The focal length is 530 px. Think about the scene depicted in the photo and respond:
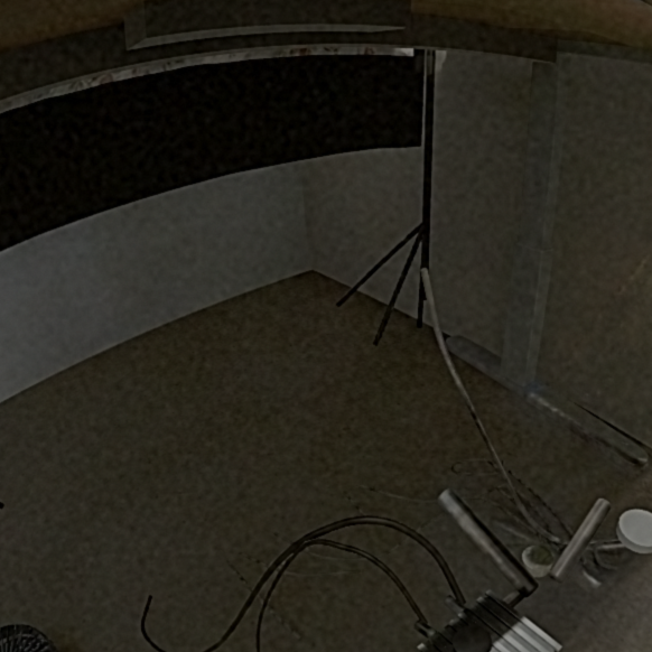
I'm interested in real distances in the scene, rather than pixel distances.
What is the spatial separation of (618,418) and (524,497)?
1.178 feet

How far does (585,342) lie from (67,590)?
1.220 meters

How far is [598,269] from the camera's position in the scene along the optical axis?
1042mm

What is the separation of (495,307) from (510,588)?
30.45 inches

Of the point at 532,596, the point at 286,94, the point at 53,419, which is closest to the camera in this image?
the point at 532,596

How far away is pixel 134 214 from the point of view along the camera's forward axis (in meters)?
1.666

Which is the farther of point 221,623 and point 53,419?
point 53,419

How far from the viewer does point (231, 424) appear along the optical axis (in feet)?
4.137

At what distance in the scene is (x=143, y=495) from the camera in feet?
3.496

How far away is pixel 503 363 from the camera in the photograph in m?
1.265

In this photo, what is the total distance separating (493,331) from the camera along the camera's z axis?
137.6 centimetres

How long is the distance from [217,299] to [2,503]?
1069 millimetres

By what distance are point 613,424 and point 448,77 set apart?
95.0cm

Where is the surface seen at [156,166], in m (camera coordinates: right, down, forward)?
(-0.343, -0.334, 1.023)

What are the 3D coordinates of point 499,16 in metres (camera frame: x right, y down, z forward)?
(0.212, -0.454, 0.648)

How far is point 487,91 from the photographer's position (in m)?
1.160

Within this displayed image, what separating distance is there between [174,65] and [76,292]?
37.85 inches

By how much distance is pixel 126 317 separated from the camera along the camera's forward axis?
1.746 metres

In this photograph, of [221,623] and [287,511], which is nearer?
[221,623]

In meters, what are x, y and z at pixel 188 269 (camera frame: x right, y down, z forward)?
(-0.479, -0.212, 1.839)

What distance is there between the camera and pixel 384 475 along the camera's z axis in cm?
104.4

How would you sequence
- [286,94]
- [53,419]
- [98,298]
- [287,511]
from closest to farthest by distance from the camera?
[287,511] < [286,94] < [53,419] < [98,298]
